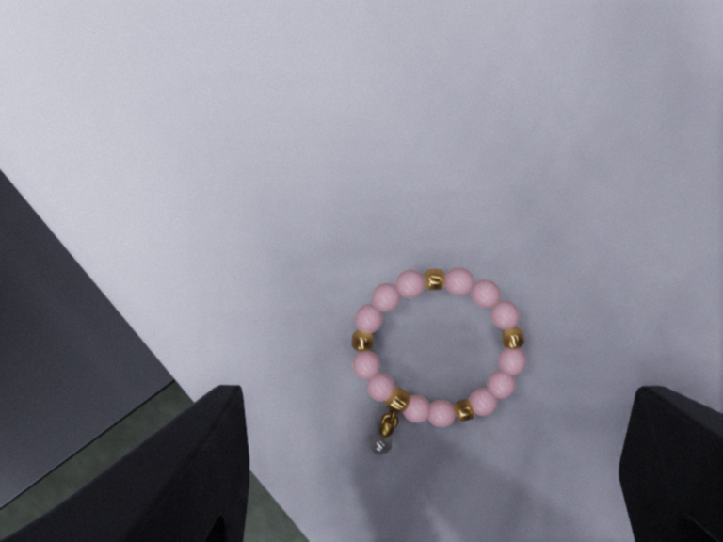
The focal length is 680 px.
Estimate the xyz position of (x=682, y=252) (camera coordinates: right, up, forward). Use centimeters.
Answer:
(4.9, 0.3, 10.4)

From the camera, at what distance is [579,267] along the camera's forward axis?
10.4 cm

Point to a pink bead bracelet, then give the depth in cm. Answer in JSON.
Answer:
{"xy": [437, 278], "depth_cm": 10.1}

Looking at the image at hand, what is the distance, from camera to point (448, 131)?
0.100 m

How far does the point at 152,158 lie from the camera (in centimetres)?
10.1

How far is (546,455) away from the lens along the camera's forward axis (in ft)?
0.362

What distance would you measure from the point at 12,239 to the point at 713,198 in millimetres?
459

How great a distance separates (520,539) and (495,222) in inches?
2.10

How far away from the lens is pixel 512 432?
4.31 inches

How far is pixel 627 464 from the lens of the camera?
0.082 metres

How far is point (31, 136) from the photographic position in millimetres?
100

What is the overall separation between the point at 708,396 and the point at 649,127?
4.4 cm

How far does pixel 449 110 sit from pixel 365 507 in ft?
0.212

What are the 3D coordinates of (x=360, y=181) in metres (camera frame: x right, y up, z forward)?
(0.000, 0.013, 0.102)

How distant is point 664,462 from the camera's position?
0.072 metres
